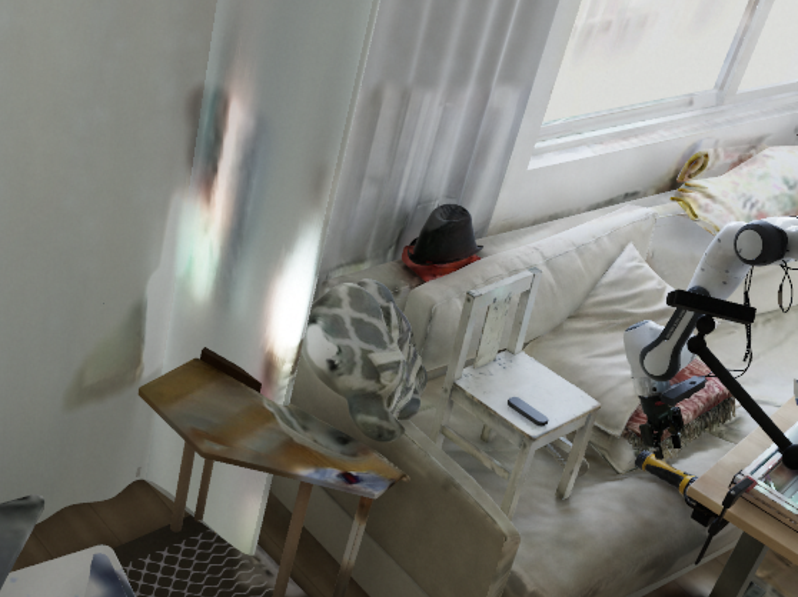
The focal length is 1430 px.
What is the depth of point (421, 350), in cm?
370.9
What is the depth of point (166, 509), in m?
3.988
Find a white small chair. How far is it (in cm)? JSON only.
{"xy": [509, 369], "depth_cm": 361.0}
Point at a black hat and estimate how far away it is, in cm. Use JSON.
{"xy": [449, 224], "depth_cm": 371.3}
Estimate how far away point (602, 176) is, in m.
4.262
